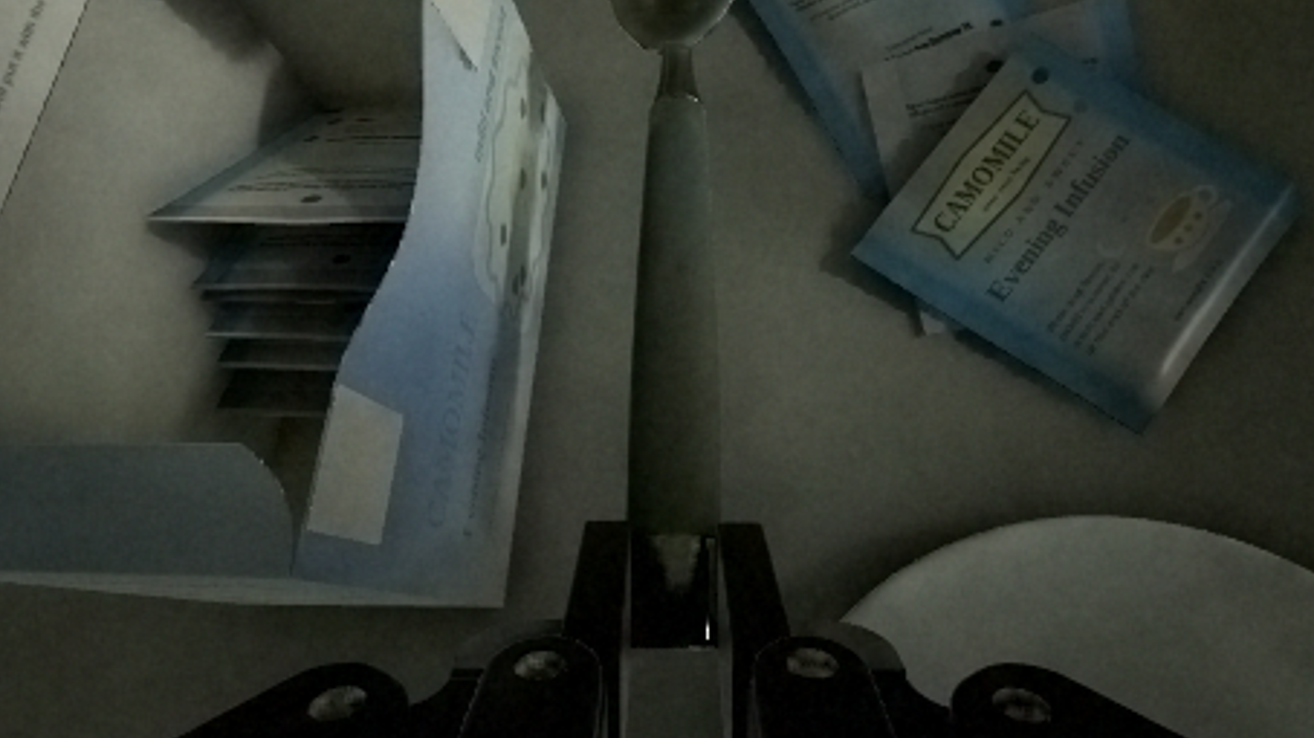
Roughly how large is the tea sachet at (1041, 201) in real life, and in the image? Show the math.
Real size ≈ 7.3 cm
Opposite edges: (941, 139), (1224, 314)
Apparent size = √((1224 − 941)² + (314 − 139)²) = 333 px
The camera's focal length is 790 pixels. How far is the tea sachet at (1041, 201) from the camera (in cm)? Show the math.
Distance from the camera = focal length × real size ÷ apparent size = 790 × 7.3 ÷ 333 = 17.3 cm
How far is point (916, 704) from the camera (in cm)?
8.1
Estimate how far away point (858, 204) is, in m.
0.201
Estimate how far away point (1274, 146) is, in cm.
19.0
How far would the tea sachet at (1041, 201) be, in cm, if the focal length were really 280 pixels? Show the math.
Distance from the camera = focal length × real size ÷ apparent size = 280 × 7.3 ÷ 333 = 6.1 cm
